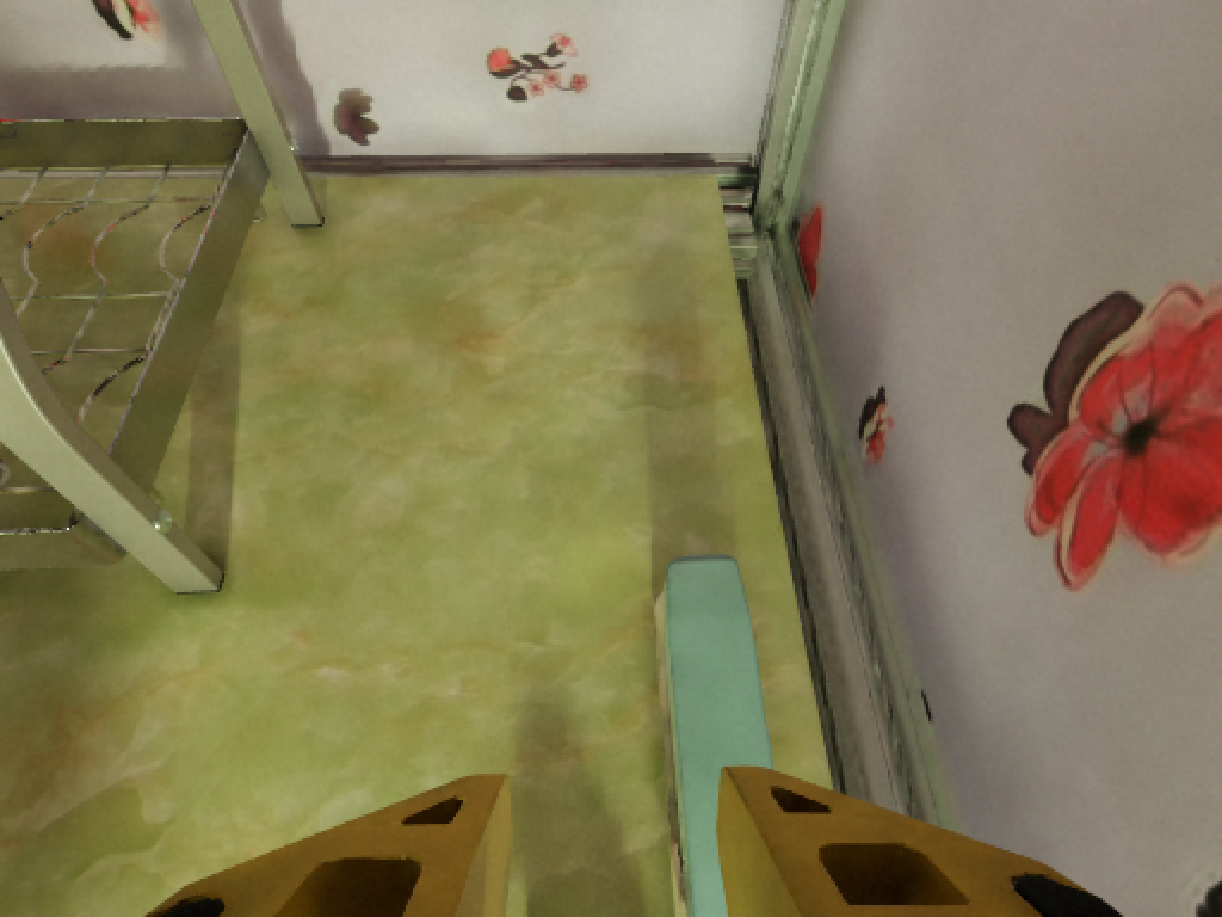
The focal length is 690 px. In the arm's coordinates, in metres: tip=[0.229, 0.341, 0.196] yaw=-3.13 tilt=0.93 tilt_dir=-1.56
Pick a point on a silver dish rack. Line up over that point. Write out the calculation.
Silver dish rack: pixel (68, 452)
Going straight down, the gripper lands at: (606, 883)
Error right in the picture ≈ -0.178 m
Error up in the picture ≈ 0.122 m
Picture right, in the arm's axes = (cos(yaw), sin(yaw)) = (cos(-3.13), sin(-3.13)) = (-1.000, -0.012)
Picture up, in the arm's axes = (-sin(yaw), cos(yaw)) = (0.012, -1.000)
Move = error right · picture right + error up · picture up = -0.178 · (-1.000, -0.012) + 0.122 · (0.012, -1.000) = (0.179, -0.120) m
Target = tip + move = (0.229, 0.341) + (0.179, -0.120) = (0.408, 0.221) m
Length of the move = √(0.179² + (-0.120)²) = 0.216 m
Lined up to begin with (within 0.02 m)? 0.216 ≥ 0.02, so no
